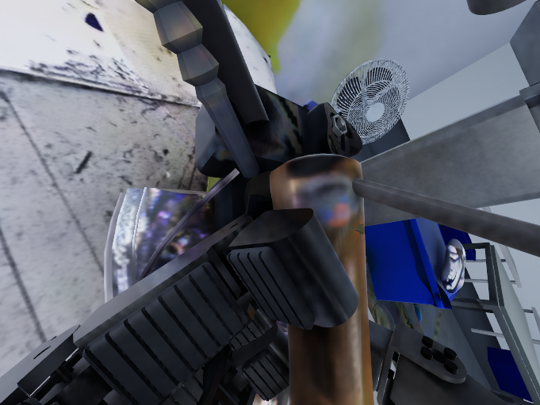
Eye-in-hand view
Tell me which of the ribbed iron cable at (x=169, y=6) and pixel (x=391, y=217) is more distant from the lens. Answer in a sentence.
Between pixel (x=391, y=217) and the ribbed iron cable at (x=169, y=6), the one that lies farther from the camera is pixel (x=391, y=217).
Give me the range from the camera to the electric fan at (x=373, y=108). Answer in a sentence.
Seen from the camera, the electric fan at (x=373, y=108) lies at a depth of 0.746 metres.
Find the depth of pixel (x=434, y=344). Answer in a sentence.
As far as I can tell, pixel (x=434, y=344) is 0.081 metres from the camera.
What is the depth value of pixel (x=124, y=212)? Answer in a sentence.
Pixel (x=124, y=212) appears at a camera distance of 0.118 metres.
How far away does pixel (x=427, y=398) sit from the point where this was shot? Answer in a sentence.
Relative to the camera, pixel (x=427, y=398) sits at a depth of 0.072 metres.
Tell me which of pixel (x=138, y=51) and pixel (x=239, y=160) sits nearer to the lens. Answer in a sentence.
Looking at pixel (x=138, y=51) and pixel (x=239, y=160), the camera sits closer to pixel (x=239, y=160).
